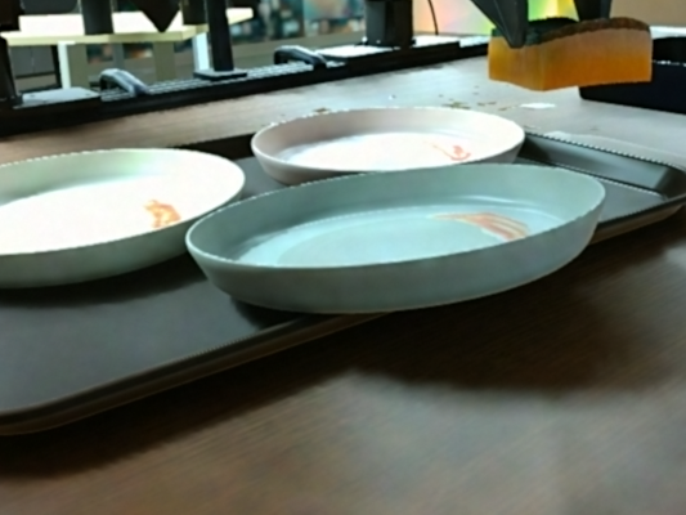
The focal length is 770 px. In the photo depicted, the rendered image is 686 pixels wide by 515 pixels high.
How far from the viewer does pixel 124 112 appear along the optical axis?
2.449ft

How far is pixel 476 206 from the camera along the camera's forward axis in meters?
0.41

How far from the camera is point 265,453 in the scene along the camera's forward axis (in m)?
0.24

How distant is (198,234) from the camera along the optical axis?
13.93 inches

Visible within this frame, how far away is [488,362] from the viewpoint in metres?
0.28

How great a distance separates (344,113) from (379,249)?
272 mm

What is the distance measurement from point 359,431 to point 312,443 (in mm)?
16

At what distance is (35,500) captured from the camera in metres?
0.23

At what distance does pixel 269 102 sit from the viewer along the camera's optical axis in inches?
31.06

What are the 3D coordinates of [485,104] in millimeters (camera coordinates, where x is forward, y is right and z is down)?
(725, 137, -147)

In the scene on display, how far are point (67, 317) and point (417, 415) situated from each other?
0.16m

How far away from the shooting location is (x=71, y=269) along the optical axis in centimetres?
34.7

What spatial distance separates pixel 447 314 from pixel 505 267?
0.06m

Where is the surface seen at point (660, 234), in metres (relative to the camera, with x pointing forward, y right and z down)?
(0.393, 0.163, -0.012)
